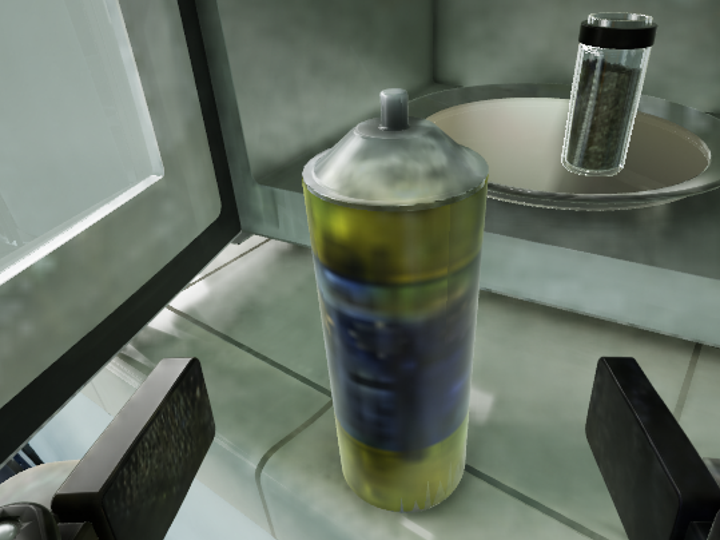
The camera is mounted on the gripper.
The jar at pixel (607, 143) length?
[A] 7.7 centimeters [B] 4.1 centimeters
[A]
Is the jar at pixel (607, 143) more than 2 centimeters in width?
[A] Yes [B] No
[A]
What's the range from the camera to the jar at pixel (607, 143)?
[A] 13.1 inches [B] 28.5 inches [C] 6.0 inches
[A]
